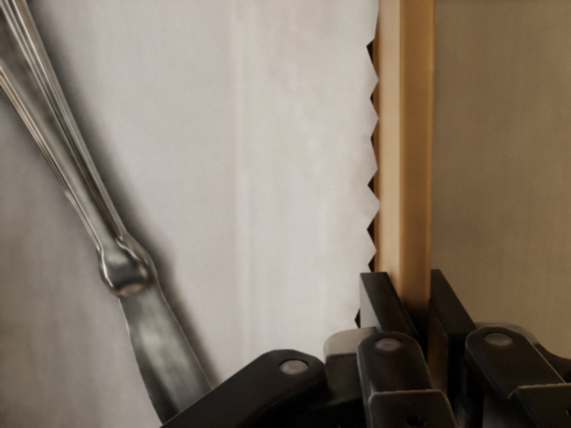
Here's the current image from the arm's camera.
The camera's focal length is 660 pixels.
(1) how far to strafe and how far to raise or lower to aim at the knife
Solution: 0.093 m left, 0.047 m up.
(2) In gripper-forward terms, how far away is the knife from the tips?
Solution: Approximately 0.027 m.
